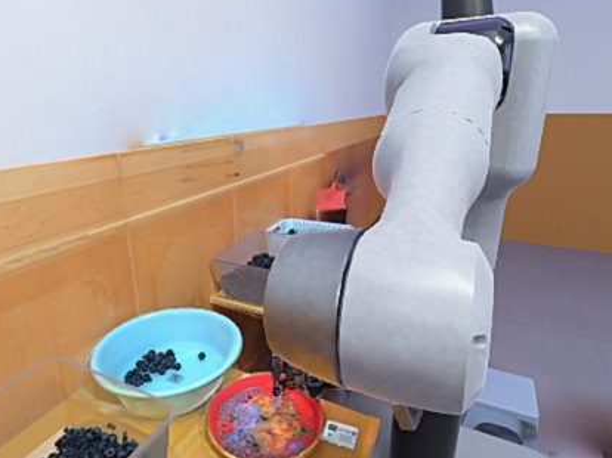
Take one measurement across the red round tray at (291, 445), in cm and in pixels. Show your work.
True size ≈ 21.0 cm
Edges: (213, 396), (310, 449)
Size in pixels = √((310 - 213)² + (449 - 396)²) = 111 px
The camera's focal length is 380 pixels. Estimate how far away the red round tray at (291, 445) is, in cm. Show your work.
Depth = focal length × true size / size in pixels = 380 × 21.0 / 111 = 71.9 cm
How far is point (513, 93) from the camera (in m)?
0.471
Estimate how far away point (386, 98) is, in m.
0.415
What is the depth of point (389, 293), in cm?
17.6
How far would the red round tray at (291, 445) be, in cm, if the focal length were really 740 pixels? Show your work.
Depth = focal length × true size / size in pixels = 740 × 21.0 / 111 = 140.0 cm
